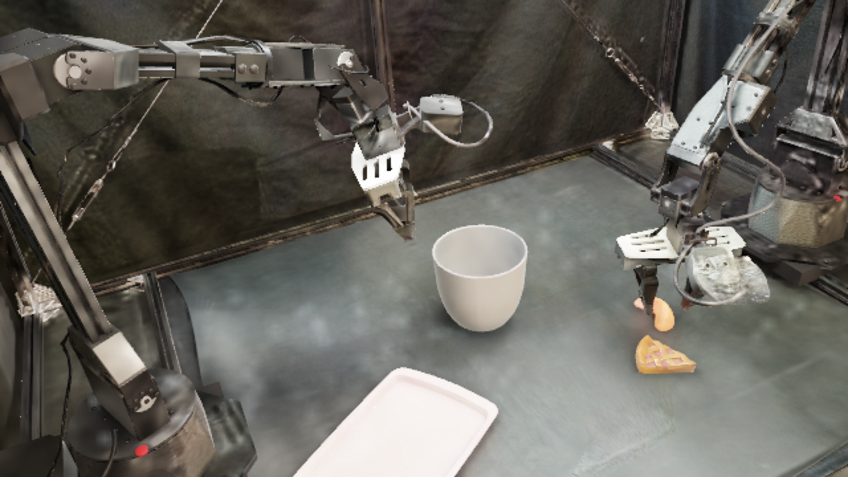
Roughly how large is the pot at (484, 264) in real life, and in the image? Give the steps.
Physical size ≈ 14.7 cm
Opposite edges: (479, 225), (479, 330)
Size in the image = 330 - 225 = 105 px
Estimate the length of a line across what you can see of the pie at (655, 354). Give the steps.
Physical size ≈ 5.9 cm
Opposite edges: (636, 354), (683, 354)
Size in the image = 683 - 636 = 47 px
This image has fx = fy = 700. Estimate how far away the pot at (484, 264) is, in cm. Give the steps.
Depth = focal length * physical size / size in the image = 700 * 14.7 / 105 = 98.0 cm
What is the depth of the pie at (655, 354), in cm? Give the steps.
Depth = focal length * physical size / size in the image = 700 * 5.9 / 47 = 87.9 cm
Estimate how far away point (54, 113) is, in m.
0.97
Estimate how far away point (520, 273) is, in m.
0.90
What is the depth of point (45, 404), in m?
0.89
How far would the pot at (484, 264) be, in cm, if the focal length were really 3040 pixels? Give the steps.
Depth = focal length * physical size / size in the image = 3040 * 14.7 / 105 = 425.6 cm
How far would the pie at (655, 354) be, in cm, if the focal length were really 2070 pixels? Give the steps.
Depth = focal length * physical size / size in the image = 2070 * 5.9 / 47 = 259.9 cm
